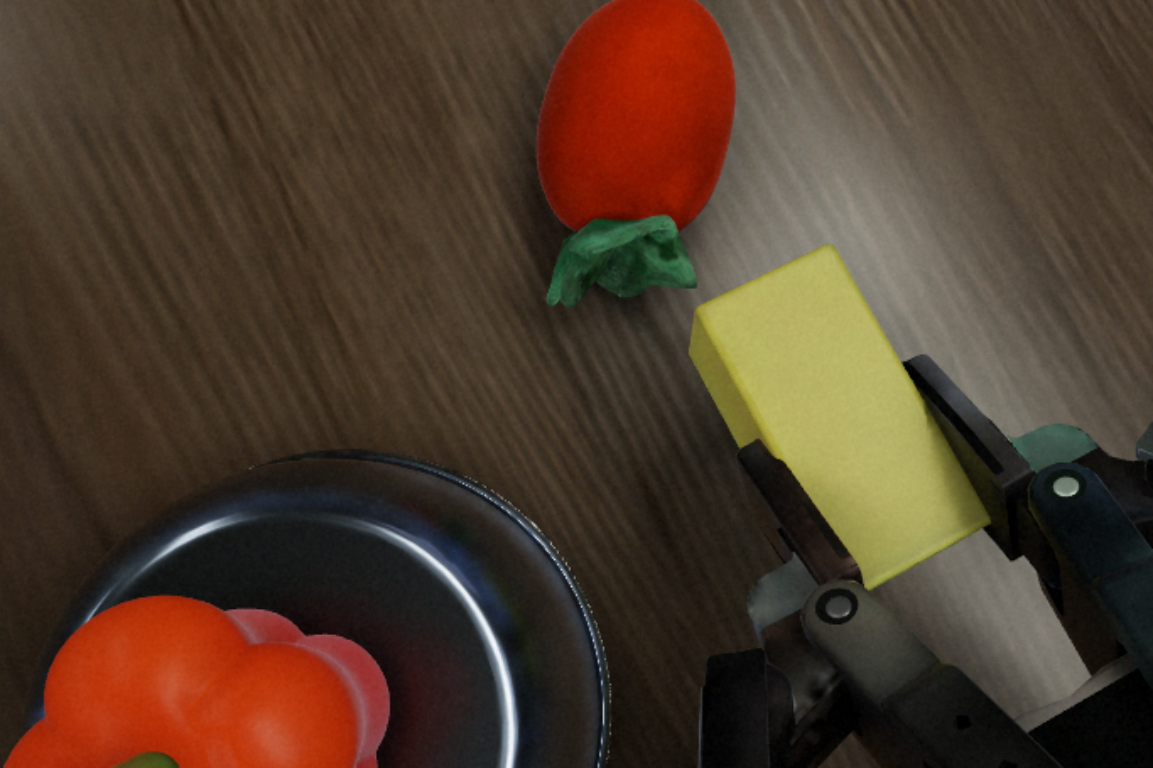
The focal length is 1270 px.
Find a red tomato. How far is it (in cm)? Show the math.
Location: (649, 63)
Edges: (537, 147), (727, 147)
Size in pixels = 727 - 537 = 190 px
Physical size ≈ 4.1 cm
Depth = focal length * physical size / size in pixels = 1270 * 4.1 / 190 = 27.4 cm
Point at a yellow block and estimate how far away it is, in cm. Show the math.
Location: (758, 351)
Edges: (749, 282), (913, 566)
Size in pixels = sqrt((913 - 749)^2 + (566 - 282)^2) = 328 px
Physical size ≈ 5.9 cm
Depth = focal length * physical size / size in pixels = 1270 * 5.9 / 328 = 22.8 cm
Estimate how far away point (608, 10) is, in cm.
27.5
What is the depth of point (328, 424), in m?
0.289
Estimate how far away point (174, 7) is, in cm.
30.5
